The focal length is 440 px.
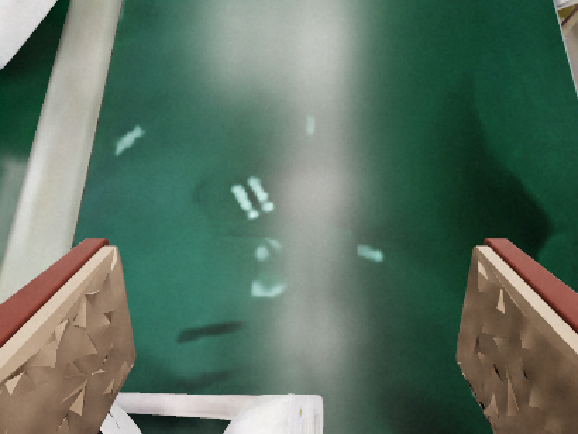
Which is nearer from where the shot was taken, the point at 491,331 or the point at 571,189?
the point at 491,331

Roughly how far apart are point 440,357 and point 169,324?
16.8 centimetres

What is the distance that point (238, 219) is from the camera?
0.980ft

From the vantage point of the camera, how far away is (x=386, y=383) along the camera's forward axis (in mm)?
261

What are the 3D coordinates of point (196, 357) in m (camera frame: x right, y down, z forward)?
(-0.055, 0.084, 0.264)

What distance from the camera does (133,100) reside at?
0.332 metres

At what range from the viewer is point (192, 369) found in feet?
0.856

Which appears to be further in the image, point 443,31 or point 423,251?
point 443,31

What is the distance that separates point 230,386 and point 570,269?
9.22 inches

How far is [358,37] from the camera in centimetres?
36.2

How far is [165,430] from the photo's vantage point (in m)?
0.248

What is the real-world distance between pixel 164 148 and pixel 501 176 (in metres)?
0.242

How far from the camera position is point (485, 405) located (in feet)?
0.209

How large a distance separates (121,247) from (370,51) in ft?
0.789

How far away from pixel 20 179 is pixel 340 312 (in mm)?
235

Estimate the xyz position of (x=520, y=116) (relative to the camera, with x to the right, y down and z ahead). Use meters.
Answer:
(0.177, -0.077, 0.338)

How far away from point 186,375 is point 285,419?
5.92 inches

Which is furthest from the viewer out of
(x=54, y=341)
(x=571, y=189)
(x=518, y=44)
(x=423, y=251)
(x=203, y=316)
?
(x=518, y=44)

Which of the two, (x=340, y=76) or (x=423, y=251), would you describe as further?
(x=340, y=76)

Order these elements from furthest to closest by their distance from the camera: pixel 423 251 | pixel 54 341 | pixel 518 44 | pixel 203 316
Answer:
pixel 518 44
pixel 423 251
pixel 203 316
pixel 54 341

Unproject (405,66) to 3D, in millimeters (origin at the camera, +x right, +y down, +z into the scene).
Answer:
(92, -118, 352)

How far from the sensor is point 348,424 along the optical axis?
0.826 feet

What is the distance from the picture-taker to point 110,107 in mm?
329
